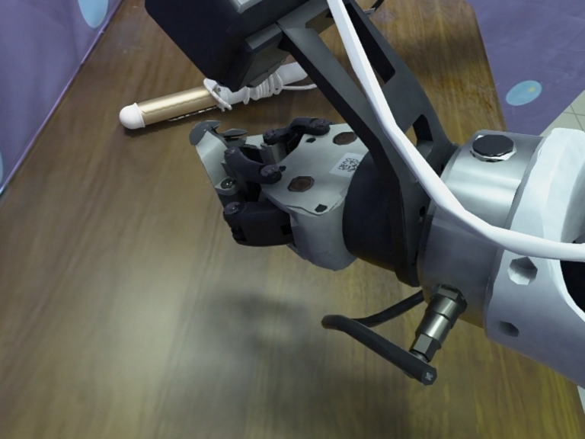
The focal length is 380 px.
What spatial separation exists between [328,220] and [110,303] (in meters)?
0.276

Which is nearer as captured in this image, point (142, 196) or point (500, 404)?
point (500, 404)

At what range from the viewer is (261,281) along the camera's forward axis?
383 mm

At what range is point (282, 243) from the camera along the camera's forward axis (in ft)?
0.620

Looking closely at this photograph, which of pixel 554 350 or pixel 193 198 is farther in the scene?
pixel 193 198

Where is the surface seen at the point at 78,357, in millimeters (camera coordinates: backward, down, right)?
(-324, 117, -181)

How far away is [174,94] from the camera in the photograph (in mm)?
456

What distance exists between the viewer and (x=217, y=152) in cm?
20.5

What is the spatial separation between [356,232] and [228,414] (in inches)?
9.31

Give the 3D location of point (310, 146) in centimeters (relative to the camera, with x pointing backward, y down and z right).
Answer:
(-19.7, -3.8, 0.9)

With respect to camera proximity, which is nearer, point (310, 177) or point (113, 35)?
point (310, 177)

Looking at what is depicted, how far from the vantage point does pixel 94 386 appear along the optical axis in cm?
31.5

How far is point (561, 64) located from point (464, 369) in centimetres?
80.9

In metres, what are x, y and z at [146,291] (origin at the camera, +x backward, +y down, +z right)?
(-0.361, 0.068, -0.138)

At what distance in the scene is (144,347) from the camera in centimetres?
33.6

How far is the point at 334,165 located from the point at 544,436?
1.137 feet

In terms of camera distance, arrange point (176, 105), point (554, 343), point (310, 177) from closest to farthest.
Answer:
1. point (554, 343)
2. point (310, 177)
3. point (176, 105)

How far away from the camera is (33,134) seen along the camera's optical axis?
0.436 meters

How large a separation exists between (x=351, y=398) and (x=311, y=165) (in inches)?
9.63

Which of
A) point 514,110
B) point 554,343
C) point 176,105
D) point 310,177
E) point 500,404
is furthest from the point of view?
point 514,110

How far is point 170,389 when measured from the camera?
0.322 m

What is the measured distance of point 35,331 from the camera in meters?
0.330

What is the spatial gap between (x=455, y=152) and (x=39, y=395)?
0.352 m
